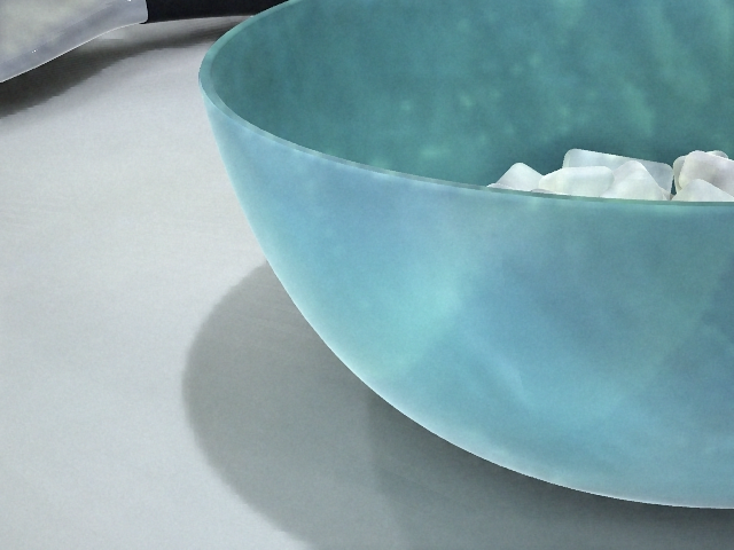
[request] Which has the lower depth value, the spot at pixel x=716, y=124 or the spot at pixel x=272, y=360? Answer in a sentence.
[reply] The nearer one is the spot at pixel x=272, y=360.
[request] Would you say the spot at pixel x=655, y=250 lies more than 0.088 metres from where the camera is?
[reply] Yes.
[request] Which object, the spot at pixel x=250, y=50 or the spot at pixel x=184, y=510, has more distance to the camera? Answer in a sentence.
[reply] That would be the spot at pixel x=250, y=50.
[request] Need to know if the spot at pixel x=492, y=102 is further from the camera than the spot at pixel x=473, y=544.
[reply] Yes.
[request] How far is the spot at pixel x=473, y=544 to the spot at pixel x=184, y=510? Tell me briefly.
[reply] Approximately 0.051 metres.
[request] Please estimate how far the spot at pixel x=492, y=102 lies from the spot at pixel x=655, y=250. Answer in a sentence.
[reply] They're about 0.158 metres apart.
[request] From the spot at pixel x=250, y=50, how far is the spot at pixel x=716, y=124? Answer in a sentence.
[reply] That's roughly 0.125 metres.
